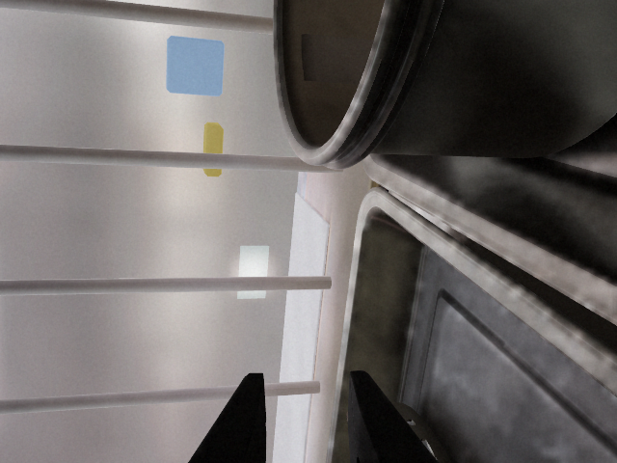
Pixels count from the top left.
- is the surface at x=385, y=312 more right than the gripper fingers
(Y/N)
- Y
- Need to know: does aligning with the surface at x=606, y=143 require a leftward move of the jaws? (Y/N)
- N
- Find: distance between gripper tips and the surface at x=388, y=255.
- Something like 25.6 centimetres.
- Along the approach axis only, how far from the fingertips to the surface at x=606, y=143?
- Something like 12.0 centimetres.
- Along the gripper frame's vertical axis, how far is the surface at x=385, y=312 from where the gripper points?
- The gripper's vertical error to the surface at x=385, y=312, expressed in its own frame, is 14.4 centimetres down.
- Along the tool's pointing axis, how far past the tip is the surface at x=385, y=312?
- About 21.8 centimetres.
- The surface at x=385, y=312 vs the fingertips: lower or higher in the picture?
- In the picture, the surface at x=385, y=312 appears higher than the fingertips.
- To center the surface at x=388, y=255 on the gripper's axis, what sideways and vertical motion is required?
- It's 5.6 centimetres to the right and 10.6 centimetres down.
